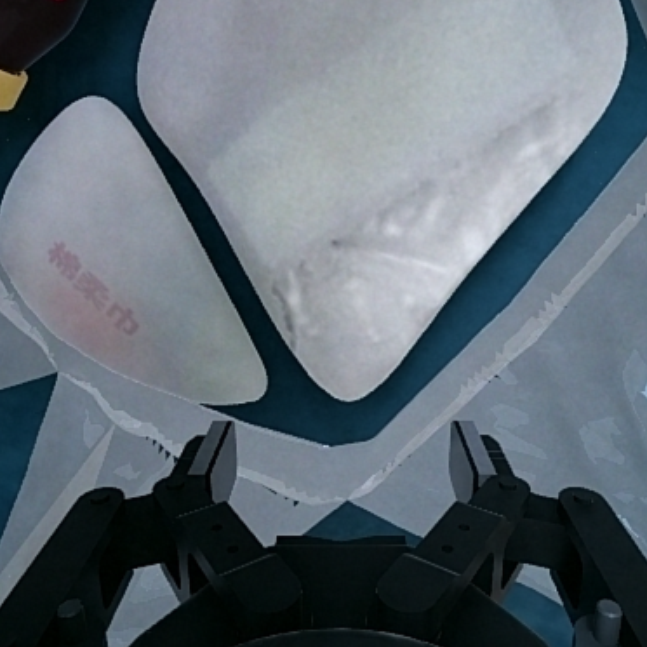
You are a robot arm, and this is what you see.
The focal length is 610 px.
Please report the distance between the lens and the point at column 486, row 552.
A. 11 inches B. 5 inches
B.
Estimate how far the point at column 606, row 580 lies from the point at column 79, row 639 in the physical scene.
A. 9 inches B. 4 inches
B.
what is distance of the point at column 195, row 7 to the camera
A. 10 inches B. 17 inches C. 7 inches
A.
Distance, the point at column 362, row 129 to the point at column 195, row 7?
A. 4 inches B. 2 inches
A.
